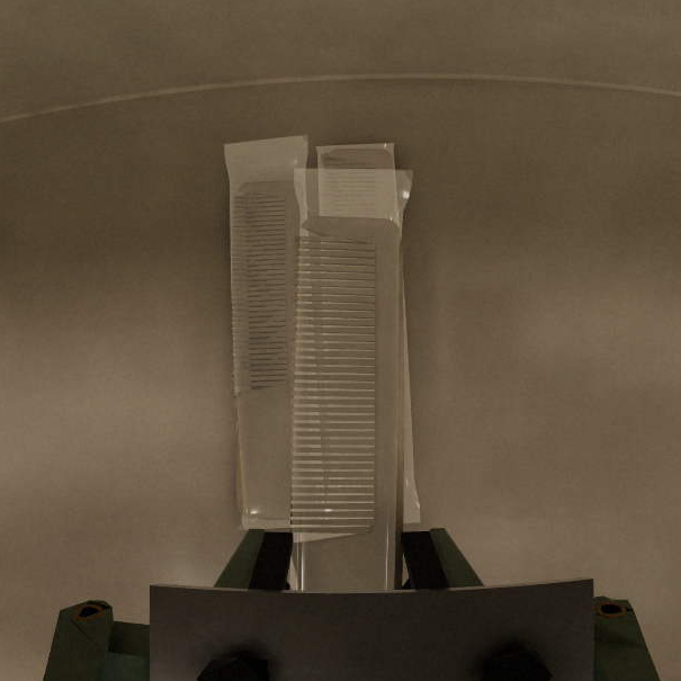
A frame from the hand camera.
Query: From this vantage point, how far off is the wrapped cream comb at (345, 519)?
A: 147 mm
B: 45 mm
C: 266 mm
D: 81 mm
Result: A
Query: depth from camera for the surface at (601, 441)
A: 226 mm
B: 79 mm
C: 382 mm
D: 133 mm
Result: A
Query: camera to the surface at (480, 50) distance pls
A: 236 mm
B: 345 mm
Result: A
